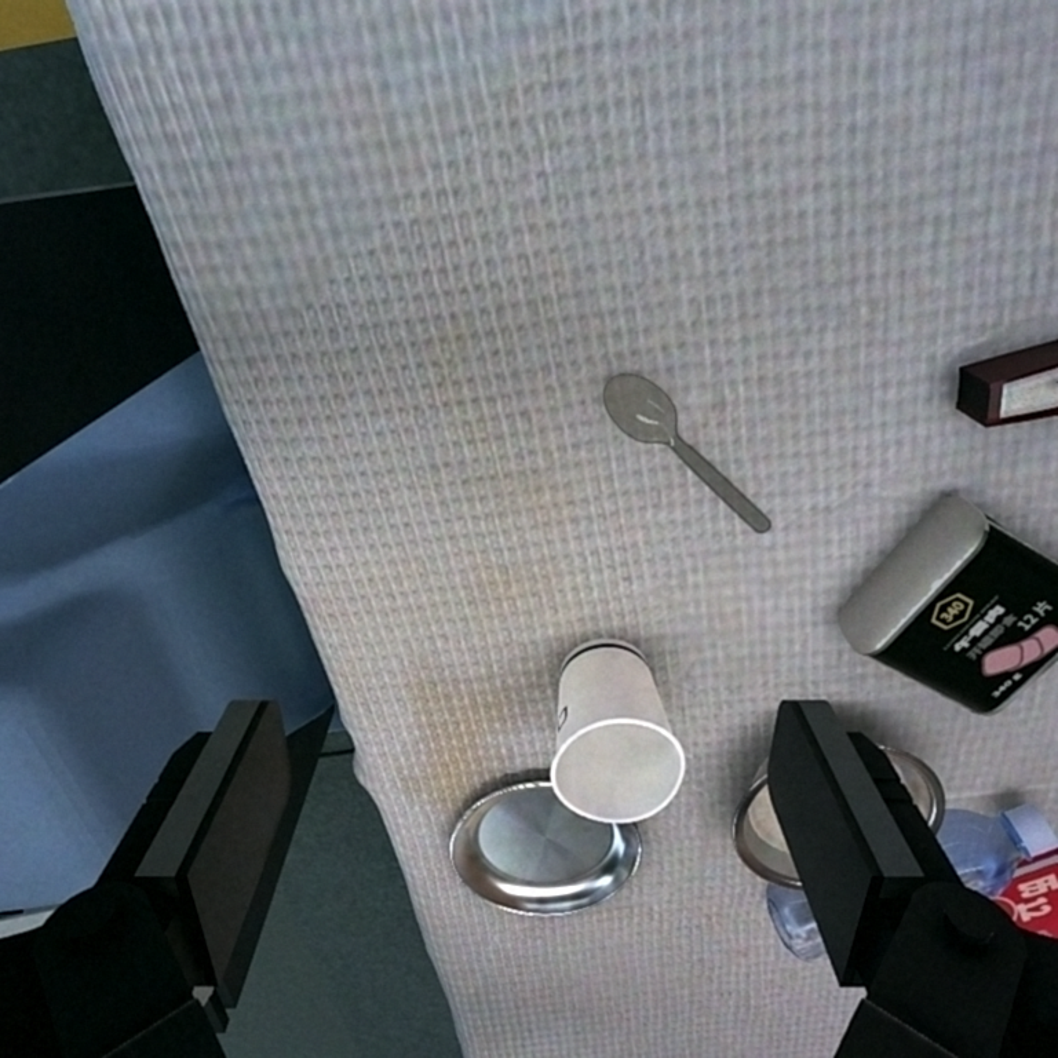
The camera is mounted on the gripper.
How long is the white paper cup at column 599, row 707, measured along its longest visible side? Around 4.1 inches long.
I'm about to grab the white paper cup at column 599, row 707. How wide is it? About 2.6 inches, judging by the image.
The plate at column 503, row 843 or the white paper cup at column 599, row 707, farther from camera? It's the plate.
